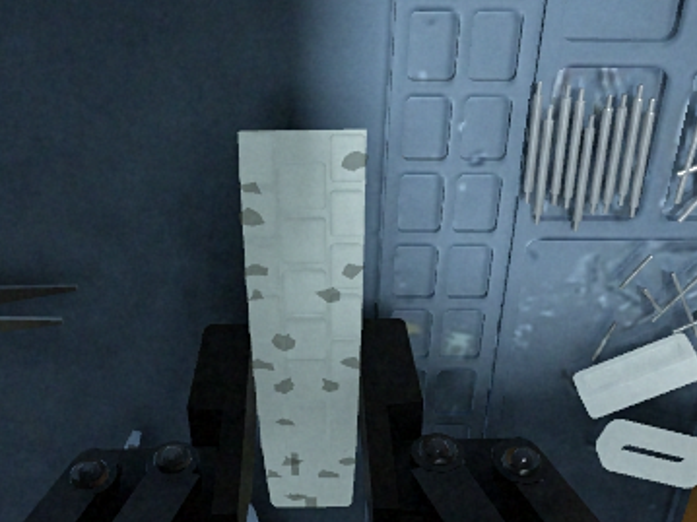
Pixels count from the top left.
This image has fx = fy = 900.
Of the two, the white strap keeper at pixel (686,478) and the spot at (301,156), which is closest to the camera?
the spot at (301,156)

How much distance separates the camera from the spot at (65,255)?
14.5 cm

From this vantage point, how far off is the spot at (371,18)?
12.6 cm

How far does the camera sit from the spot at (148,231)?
14.4 cm

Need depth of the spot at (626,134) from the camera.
14.0 cm

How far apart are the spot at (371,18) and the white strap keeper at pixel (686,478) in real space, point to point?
10.5 cm

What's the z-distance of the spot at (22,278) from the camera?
14.7 cm

